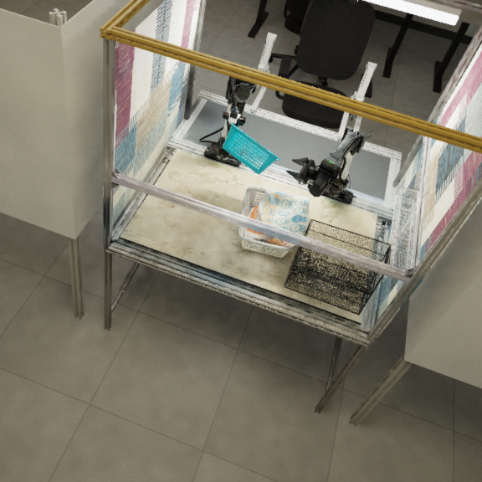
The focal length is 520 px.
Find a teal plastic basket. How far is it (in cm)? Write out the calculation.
Pixel: (231, 137)
Edges: (227, 135), (268, 166)
Size in pixels = √((268 - 227)² + (166 - 135)²) = 51 px
Physical size ≈ 21.7 cm
Depth = focal length · physical size / size in pixels = 520 · 21.7 / 51 = 221.3 cm
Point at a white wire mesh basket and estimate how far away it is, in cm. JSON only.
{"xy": [397, 197], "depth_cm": 219.7}
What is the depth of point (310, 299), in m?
2.225
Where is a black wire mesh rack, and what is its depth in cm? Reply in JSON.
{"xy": [387, 258], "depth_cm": 194.5}
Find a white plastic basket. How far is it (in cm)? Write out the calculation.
Pixel: (284, 250)
Edges: (239, 236), (286, 252)
Size in pixels = √((286 - 239)² + (252 - 236)²) = 50 px
Physical size ≈ 22.8 cm
Depth = focal length · physical size / size in pixels = 520 · 22.8 / 50 = 237.1 cm
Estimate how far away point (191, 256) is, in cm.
229.4
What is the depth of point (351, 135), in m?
2.274
